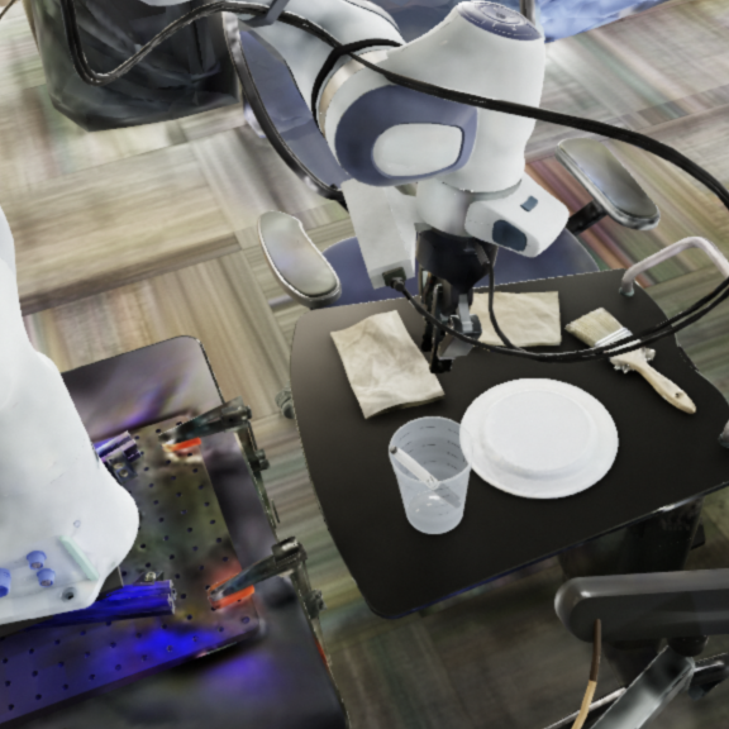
Estimate how far from the lens the paintbrush near column 677, row 395 is. (Unit: feet) Roughly is fine. Digits only. Answer: 4
distance from camera to the white plate near column 568, row 432? (Unit: feet) Roughly is fine. Digits only. Answer: 4
Between the beige rectangular sheet near column 380, row 381 and point column 274, row 460, which is nearer the lens? Answer: beige rectangular sheet near column 380, row 381
I need to know: is point column 168, row 271 over 4 ft from the camera? Answer: Yes
How much distance separates the camera from point column 310, row 495? (Unit: feet) Roughly is fine. Digits only. Answer: 7
Out of point column 352, row 651 and point column 313, row 385, which is closer in? Answer: point column 313, row 385
What's the range from the camera to point column 196, row 430? (Unit: feet) Roughly is fine. Digits only. Answer: 4
